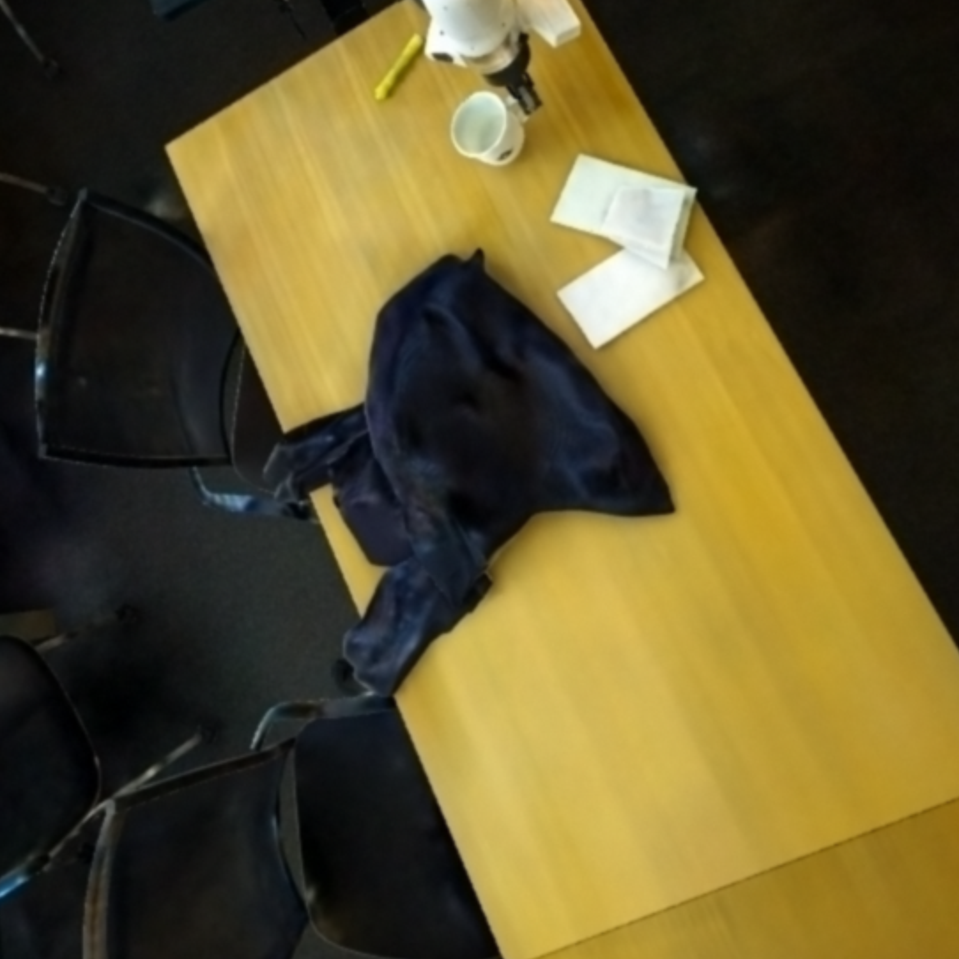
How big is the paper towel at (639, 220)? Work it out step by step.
True size ≈ 10.8 cm
Opposite edges: (608, 213), (675, 229)
Size in pixels = √((675 - 608)² + (229 - 213)²) = 69 px
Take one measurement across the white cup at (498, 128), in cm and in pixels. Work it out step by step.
True size ≈ 11.1 cm
Opposite edges: (453, 122), (523, 132)
Size in pixels = √((523 - 453)² + (132 - 122)²) = 71 px
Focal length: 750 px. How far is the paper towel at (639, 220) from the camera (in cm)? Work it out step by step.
Distance = focal length × true size / size in pixels = 750 × 10.8 / 69 = 117.4 cm
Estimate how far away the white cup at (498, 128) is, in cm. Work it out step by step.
Distance = focal length × true size / size in pixels = 750 × 11.1 / 71 = 117.3 cm
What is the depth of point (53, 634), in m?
2.178
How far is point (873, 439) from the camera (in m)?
1.723
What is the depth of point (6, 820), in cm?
161.0
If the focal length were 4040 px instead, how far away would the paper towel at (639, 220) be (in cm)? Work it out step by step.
Distance = focal length × true size / size in pixels = 4040 × 10.8 / 69 = 632.3 cm
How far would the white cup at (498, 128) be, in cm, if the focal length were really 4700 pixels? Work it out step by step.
Distance = focal length × true size / size in pixels = 4700 × 11.1 / 71 = 734.8 cm
